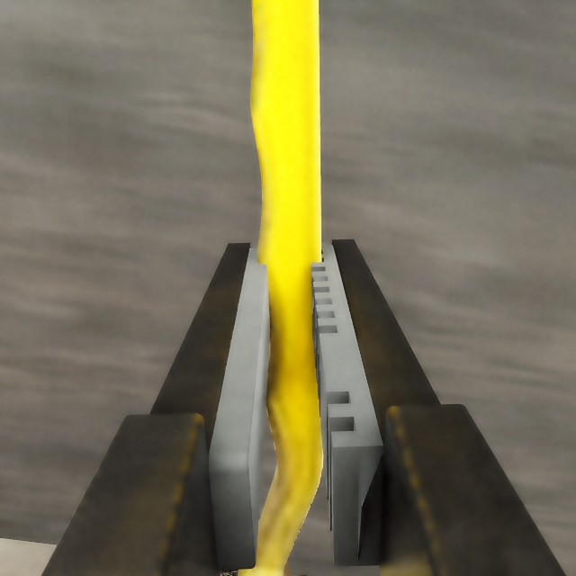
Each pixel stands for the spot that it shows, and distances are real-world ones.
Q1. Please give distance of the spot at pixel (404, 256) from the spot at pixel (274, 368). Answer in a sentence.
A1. My estimate is 8.9 centimeters.

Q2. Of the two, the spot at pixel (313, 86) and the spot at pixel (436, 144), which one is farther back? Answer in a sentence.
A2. The more distant is the spot at pixel (436, 144).

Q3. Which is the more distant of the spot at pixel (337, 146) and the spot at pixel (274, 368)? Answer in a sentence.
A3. The spot at pixel (337, 146) sits farther back.

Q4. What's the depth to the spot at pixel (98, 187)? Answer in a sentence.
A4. That's 16.3 centimeters.

